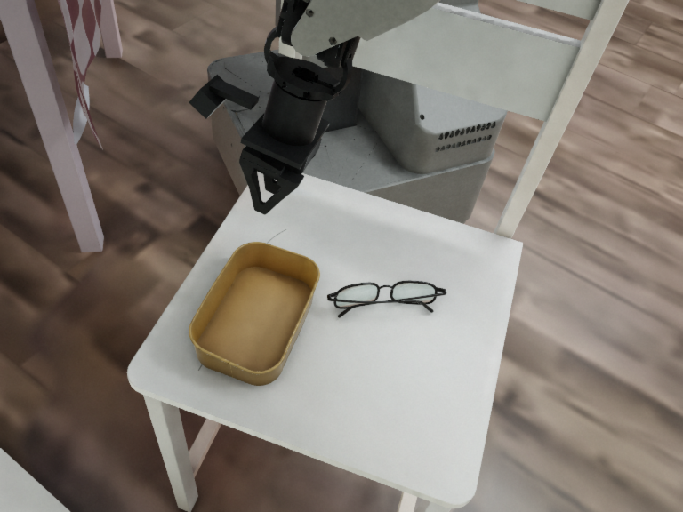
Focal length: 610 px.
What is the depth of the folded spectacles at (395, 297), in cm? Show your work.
Real size ≈ 14.3 cm
Edge pixels: (331, 301), (445, 294)
Apparent size = √((445 - 331)² + (301 - 294)²) = 114 px
Depth = focal length · real size / apparent size = 610 · 14.3 / 114 = 76.5 cm
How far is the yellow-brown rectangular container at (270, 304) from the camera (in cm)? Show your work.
Real size ≈ 17.2 cm
Edge pixels: (223, 374), (281, 248)
Apparent size = √((281 - 223)² + (374 - 248)²) = 139 px
Depth = focal length · real size / apparent size = 610 · 17.2 / 139 = 75.5 cm
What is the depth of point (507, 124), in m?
1.75
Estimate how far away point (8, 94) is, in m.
1.63
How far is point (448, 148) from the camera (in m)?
1.20
